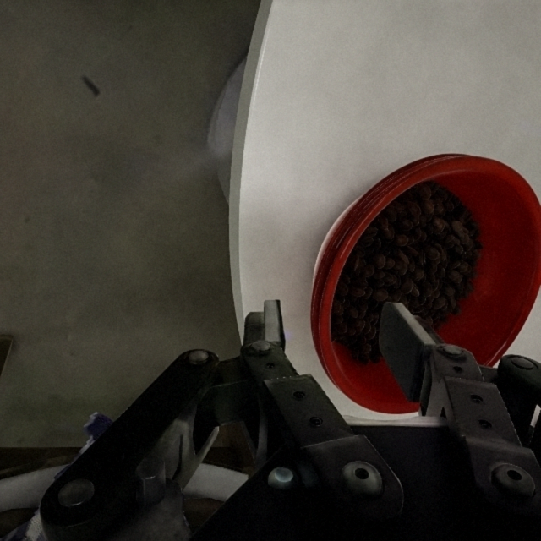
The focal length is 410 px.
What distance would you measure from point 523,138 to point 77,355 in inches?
39.90

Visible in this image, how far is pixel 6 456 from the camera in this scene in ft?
2.295

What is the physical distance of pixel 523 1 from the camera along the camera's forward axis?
0.279 metres

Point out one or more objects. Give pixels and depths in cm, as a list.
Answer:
- red bowl (504, 188): 24.4 cm

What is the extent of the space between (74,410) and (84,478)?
1134 mm

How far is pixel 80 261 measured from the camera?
942mm

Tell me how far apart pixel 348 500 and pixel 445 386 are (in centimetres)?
4.8

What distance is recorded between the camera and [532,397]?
11.0 centimetres

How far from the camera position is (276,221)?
0.266m

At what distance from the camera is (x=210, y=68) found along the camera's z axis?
910 millimetres

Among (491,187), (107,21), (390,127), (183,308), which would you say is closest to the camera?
(491,187)

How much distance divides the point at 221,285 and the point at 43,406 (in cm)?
53.2

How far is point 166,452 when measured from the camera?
90 mm

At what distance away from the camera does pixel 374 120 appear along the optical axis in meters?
0.268

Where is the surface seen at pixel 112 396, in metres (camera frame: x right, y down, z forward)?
(-0.417, 0.332, 1.081)

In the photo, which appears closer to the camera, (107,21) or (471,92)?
(471,92)

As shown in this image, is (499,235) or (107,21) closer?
(499,235)

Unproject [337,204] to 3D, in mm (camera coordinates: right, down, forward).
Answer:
(46, -44, 279)
